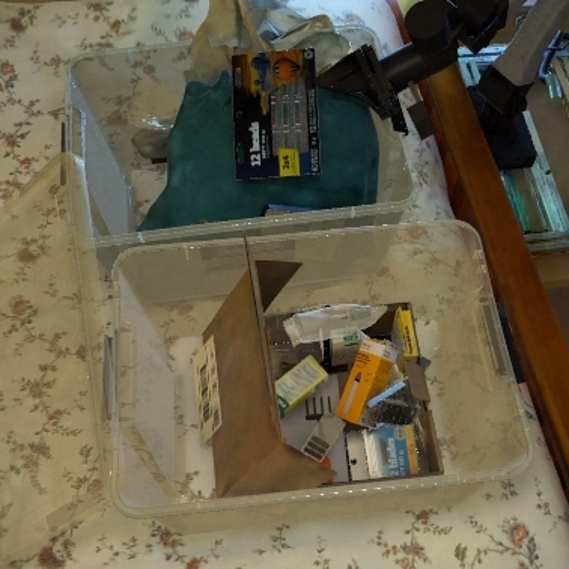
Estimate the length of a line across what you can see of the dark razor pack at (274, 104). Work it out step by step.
Actual size ≈ 19.9 cm
Opposite edges: (272, 51), (278, 177)
Apparent size = √((278 − 272)² + (177 − 51)²) = 126 px
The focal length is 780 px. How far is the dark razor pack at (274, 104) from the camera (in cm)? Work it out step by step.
Distance = focal length × actual size ÷ apparent size = 780 × 19.9 ÷ 126 = 123.2 cm
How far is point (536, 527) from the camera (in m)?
1.191
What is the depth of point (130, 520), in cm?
118.7
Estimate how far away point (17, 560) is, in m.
1.149
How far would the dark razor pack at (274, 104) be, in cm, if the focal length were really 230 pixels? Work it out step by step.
Distance = focal length × actual size ÷ apparent size = 230 × 19.9 ÷ 126 = 36.3 cm
